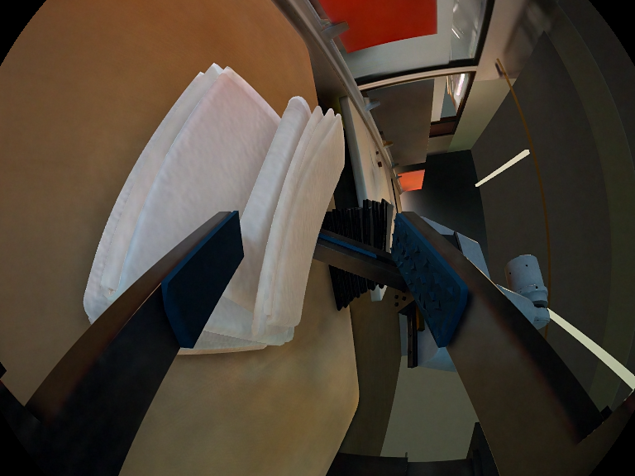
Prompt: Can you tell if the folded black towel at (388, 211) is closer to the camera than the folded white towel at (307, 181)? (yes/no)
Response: No

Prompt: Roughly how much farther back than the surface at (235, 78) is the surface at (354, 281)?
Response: 28.6 centimetres

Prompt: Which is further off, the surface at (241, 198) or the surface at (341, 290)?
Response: The surface at (341, 290)

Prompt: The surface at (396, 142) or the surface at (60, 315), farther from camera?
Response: The surface at (396, 142)

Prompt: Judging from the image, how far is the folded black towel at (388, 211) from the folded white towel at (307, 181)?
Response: 31.0 centimetres

